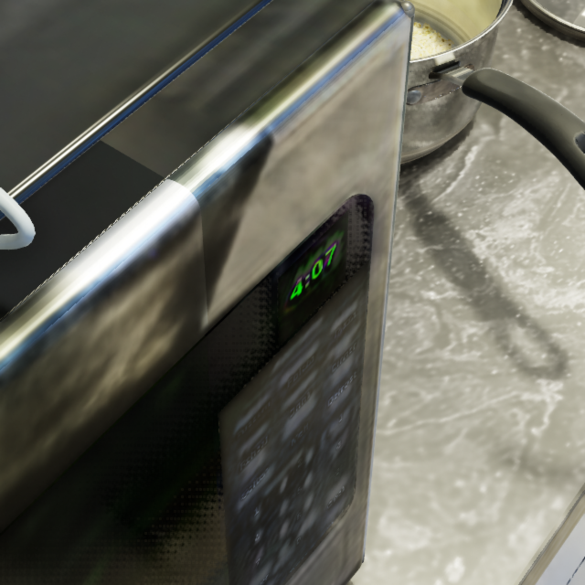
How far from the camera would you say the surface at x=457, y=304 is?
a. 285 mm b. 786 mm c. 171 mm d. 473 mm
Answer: b. 786 mm
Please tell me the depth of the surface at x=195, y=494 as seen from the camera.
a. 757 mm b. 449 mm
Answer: b. 449 mm
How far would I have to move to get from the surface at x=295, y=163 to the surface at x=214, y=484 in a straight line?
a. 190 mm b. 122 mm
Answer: b. 122 mm
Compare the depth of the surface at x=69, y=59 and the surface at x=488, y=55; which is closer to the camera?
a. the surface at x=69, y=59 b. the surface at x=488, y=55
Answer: a. the surface at x=69, y=59
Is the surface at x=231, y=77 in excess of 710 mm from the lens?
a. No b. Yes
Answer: a. No
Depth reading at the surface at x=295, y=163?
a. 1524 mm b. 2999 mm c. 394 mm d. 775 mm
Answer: c. 394 mm
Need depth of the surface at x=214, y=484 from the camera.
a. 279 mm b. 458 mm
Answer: b. 458 mm
